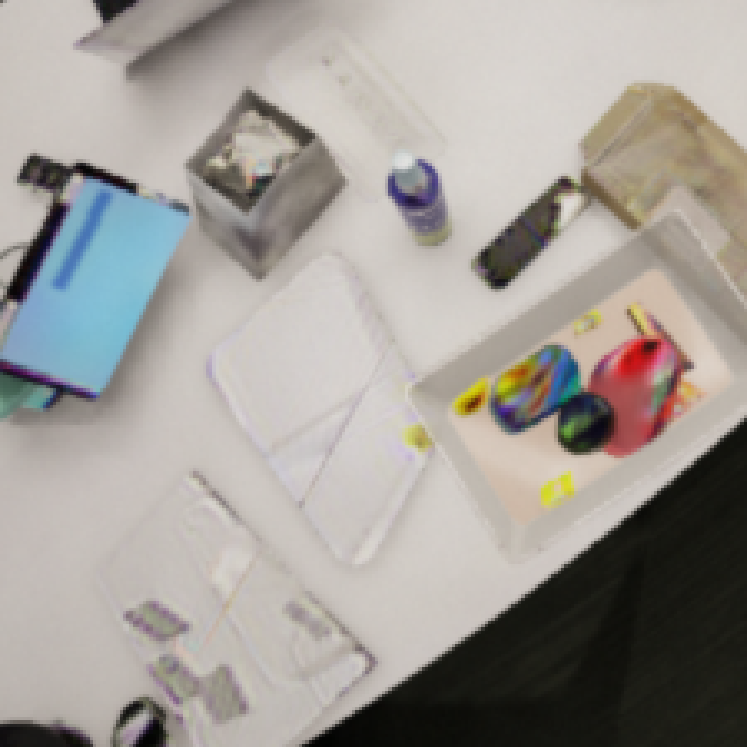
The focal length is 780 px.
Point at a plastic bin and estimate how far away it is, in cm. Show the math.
Pixel: (725, 353)
Edges: (535, 295), (655, 474)
Size in pixels = sqrt((655 - 535)^2 + (474 - 295)^2) = 216 px
Real size: about 20.0 cm
Depth = focal length * real size / size in pixels = 780 * 20.0 / 216 = 72.2 cm
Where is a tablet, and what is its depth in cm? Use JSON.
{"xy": [94, 220], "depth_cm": 79.6}
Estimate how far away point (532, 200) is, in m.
0.849
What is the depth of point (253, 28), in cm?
96.5
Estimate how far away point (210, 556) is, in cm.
86.7
